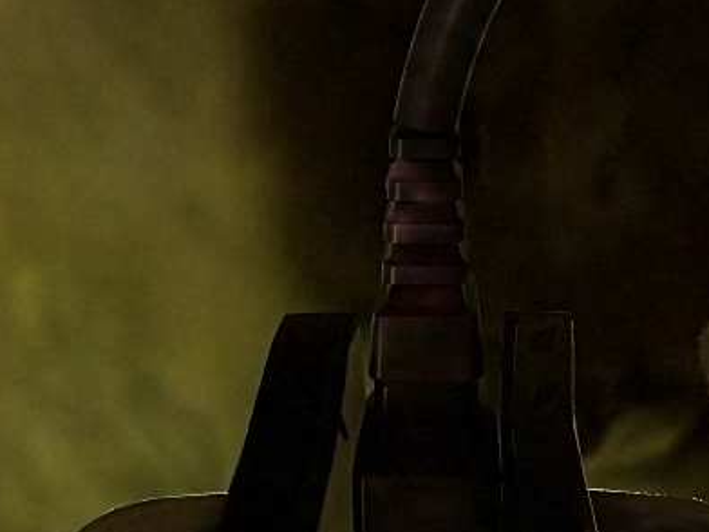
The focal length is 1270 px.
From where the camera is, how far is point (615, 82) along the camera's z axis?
126mm

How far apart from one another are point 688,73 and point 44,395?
8.0 centimetres

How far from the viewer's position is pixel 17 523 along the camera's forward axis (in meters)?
0.16

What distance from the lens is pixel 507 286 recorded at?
0.14 meters

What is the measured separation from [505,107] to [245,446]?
48 millimetres

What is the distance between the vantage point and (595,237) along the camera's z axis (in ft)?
0.44

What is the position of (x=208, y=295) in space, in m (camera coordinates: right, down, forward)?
(-0.016, 0.003, 0.141)

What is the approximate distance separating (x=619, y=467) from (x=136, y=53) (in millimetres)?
71

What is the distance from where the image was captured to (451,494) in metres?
0.11

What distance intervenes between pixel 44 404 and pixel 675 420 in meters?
0.07

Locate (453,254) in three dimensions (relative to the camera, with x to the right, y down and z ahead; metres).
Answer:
(0.009, -0.001, 0.108)

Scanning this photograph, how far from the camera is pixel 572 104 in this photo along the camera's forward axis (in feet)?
0.42

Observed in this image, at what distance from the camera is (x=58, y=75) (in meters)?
0.13

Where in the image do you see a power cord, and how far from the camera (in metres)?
[449,437], 0.110 metres

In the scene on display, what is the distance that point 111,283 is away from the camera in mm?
141
